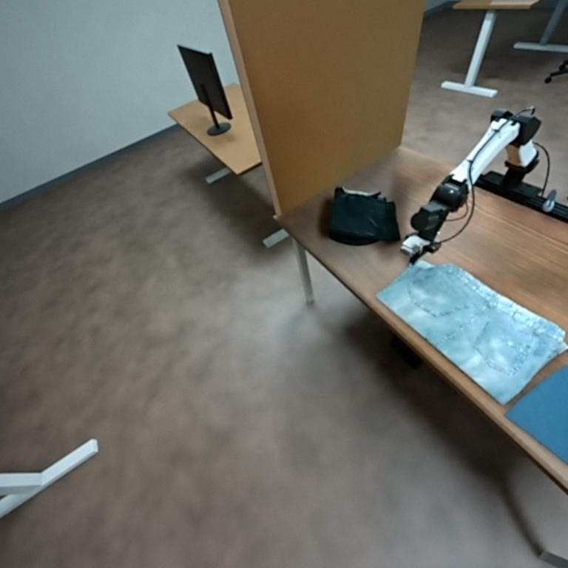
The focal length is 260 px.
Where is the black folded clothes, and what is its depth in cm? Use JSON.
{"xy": [357, 228], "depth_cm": 100.2}
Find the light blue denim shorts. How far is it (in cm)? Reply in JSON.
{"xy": [424, 296], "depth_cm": 82.9}
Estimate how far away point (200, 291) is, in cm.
204.3
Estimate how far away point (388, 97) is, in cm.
114.5
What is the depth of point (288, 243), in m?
2.165
